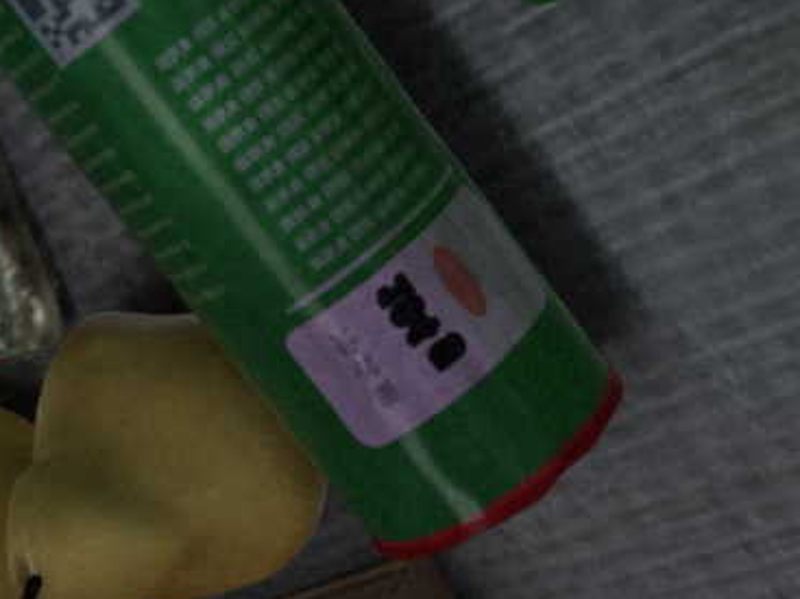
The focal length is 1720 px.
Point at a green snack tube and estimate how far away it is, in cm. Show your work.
Position in the image: (125, 46)
Edge pixels: (138, 243), (378, 54)
Span in pixels = √((378 - 138)² + (243 - 54)²) = 305 px
True span ≈ 6.3 cm
Depth = focal length · true span / span in pixels = 1720 · 6.3 / 305 = 35.5 cm
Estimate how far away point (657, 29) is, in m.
0.352
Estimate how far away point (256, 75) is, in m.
0.336
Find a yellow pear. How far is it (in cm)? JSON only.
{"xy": [136, 399], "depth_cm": 39.6}
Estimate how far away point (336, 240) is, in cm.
34.3
